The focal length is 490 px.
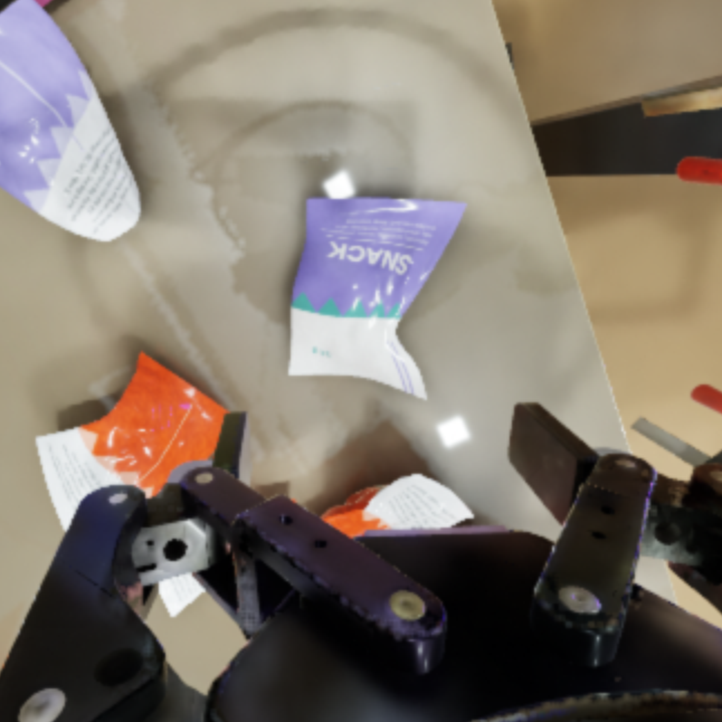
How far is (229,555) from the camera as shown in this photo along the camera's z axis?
0.381 feet

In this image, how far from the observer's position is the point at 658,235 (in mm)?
1281

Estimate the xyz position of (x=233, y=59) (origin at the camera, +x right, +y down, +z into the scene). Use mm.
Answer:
(-62, -135, 219)

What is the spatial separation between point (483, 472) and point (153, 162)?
0.26 m

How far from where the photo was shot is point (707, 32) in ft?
3.76

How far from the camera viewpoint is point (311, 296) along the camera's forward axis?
0.25m

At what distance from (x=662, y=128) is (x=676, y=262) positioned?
815 millimetres

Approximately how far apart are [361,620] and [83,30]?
258 mm

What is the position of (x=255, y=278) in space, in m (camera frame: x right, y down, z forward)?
(-0.060, -0.043, 0.252)

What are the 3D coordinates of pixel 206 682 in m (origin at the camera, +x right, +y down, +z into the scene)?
(-0.122, 0.243, 0.344)

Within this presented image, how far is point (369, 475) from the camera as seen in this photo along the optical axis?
0.999ft

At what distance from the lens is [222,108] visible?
0.735 ft

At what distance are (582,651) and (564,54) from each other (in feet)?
4.22

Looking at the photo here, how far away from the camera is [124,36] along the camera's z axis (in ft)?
0.68

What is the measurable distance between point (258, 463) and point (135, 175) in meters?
0.17

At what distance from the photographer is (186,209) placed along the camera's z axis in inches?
9.25

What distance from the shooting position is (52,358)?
0.810ft
